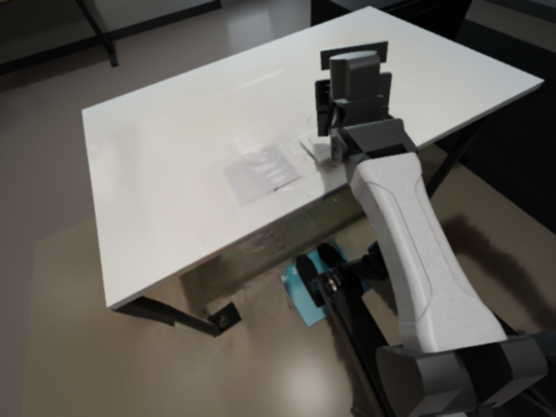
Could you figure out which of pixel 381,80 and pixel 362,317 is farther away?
pixel 362,317
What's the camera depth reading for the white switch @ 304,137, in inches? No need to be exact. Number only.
27
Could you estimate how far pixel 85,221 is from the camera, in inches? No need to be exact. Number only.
63
